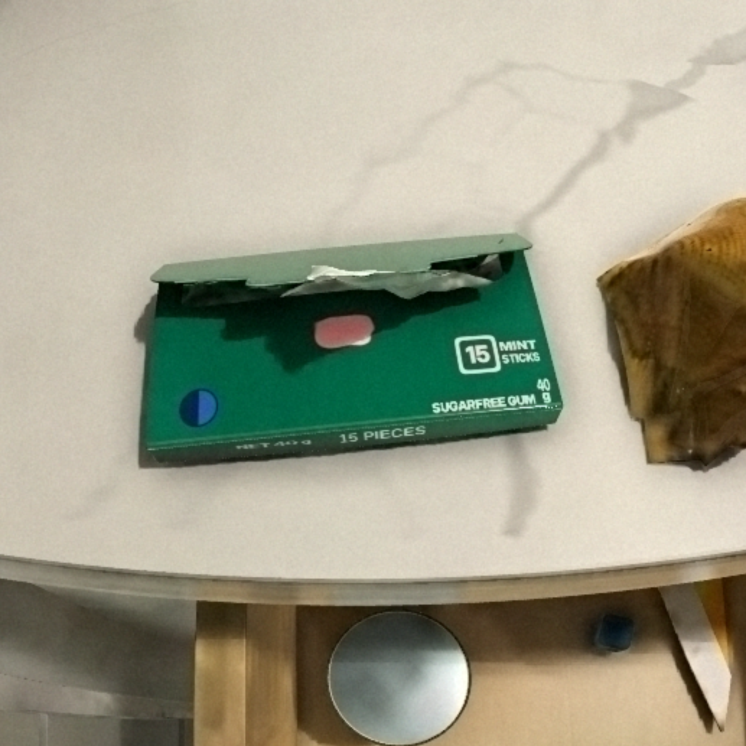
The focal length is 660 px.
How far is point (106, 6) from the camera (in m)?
0.246
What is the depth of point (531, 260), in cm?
17.5
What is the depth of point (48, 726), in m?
0.287
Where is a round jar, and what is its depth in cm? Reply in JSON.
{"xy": [400, 687], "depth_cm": 22.9}
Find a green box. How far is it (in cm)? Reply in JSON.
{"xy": [287, 362], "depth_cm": 13.8}
